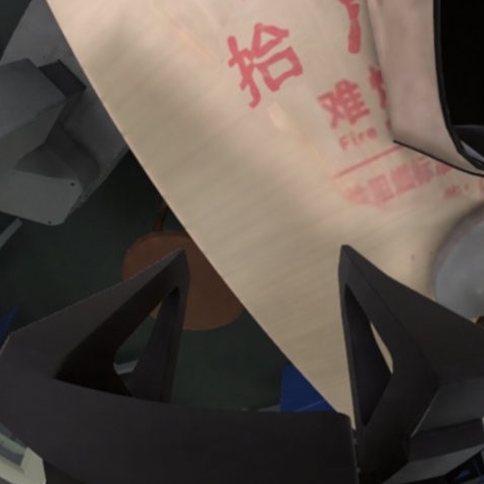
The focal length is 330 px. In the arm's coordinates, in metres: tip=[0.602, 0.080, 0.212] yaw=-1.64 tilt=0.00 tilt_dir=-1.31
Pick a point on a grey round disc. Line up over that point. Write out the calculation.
Grey round disc: pixel (473, 273)
Where the gripper would land: (273, 119)
Error right in the picture ~ 0.242 m
Error up in the picture ~ -0.172 m
Picture right, in the arm's axes = (cos(yaw), sin(yaw)) = (cos(-1.64), sin(-1.64)) = (-0.069, -0.998)
Picture up, in the arm's axes = (-sin(yaw), cos(yaw)) = (0.998, -0.069)
Move = error right * picture right + error up * picture up = 0.242 * (-0.069, -0.998) + (-0.172) * (0.998, -0.069) = (-0.188, -0.230) m
Goal = tip + move = (0.602, 0.080) + (-0.188, -0.230) = (0.414, -0.150) m
Length of the move = sqrt((-0.188)**2 + (-0.230)**2) = 0.297 m
Lined up before moving (within 0.02 m)? 0.297 >= 0.02, so no
